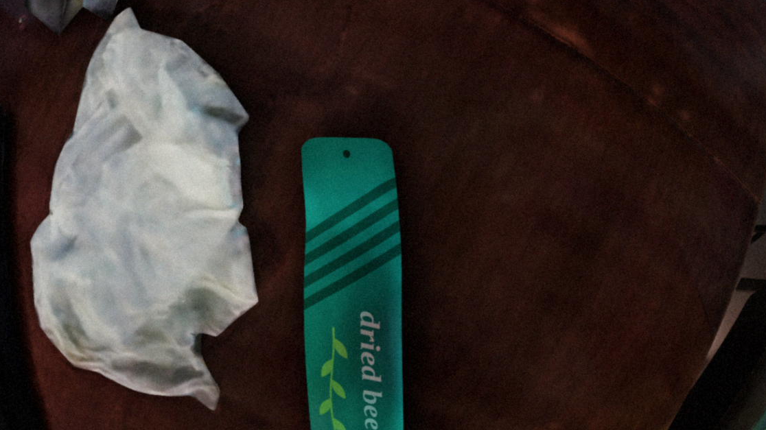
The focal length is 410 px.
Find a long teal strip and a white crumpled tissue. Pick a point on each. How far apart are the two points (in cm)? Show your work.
Long teal strip: pixel (332, 173), depth ≈ 14.5 cm
White crumpled tissue: pixel (200, 286), depth ≈ 15.1 cm
Difference in the image plane ≈ 6.7 cm
Depth difference = 15.1 - 14.5 = 0.6 cm
Straight-line distance = √(difference in the image plane² + depth difference²) = √(6.7² + 0.6²) = 6.7 cm
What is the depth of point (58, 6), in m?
0.144
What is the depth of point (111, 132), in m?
0.147
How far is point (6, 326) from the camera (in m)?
0.151
